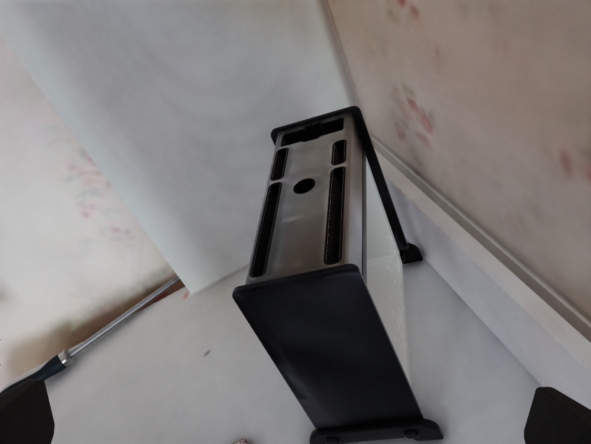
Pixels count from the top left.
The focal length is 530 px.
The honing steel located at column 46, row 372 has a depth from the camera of 663 mm.
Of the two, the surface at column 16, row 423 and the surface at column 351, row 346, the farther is the surface at column 351, row 346.
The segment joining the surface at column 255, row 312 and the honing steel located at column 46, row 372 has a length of 435 mm.
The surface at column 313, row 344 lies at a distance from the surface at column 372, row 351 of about 43 mm.
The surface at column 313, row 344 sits 378 mm from the camera.
